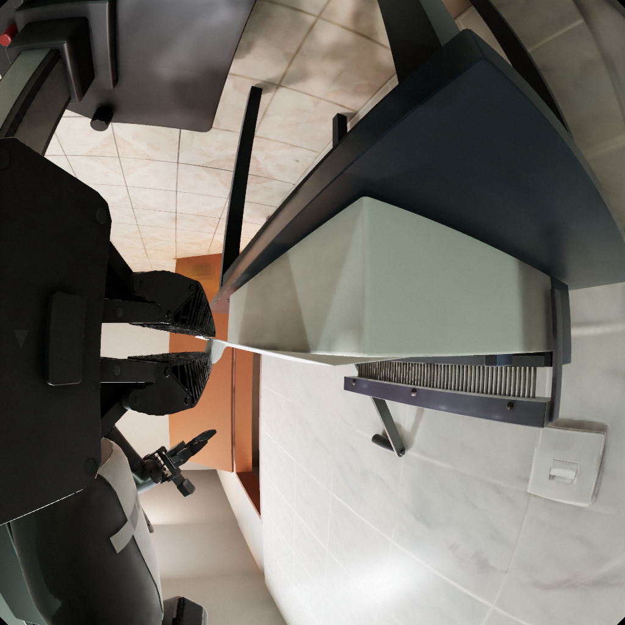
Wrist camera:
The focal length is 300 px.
range to the white wall switch rocker at pixel x=563, y=470: 287 millimetres.
the point at x=295, y=99 to the point at x=310, y=406 straight line: 1148 millimetres.
distance camera to the point at x=310, y=406: 1124 millimetres.
